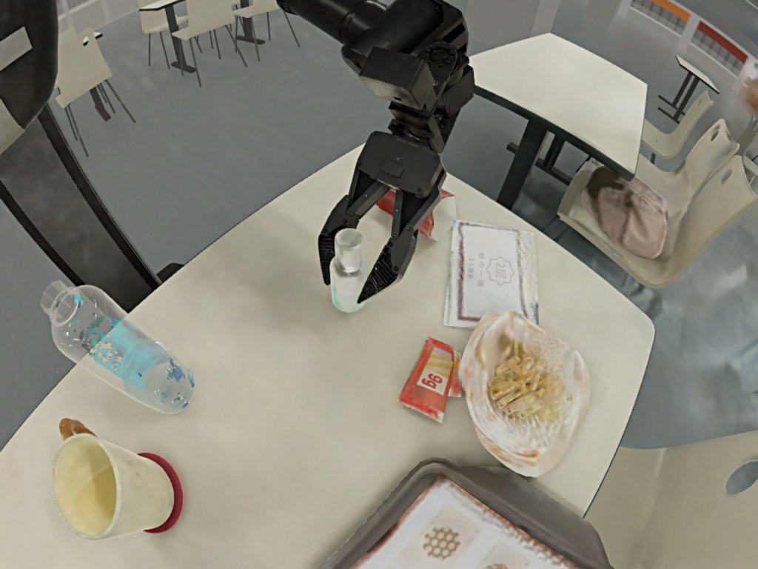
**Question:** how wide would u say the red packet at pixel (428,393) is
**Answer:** My estimate is 2.3 inches.

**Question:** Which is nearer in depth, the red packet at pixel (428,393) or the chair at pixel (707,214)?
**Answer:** The red packet is nearer the lens.

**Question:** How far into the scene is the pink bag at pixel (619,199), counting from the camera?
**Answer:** About 34.0 inches.

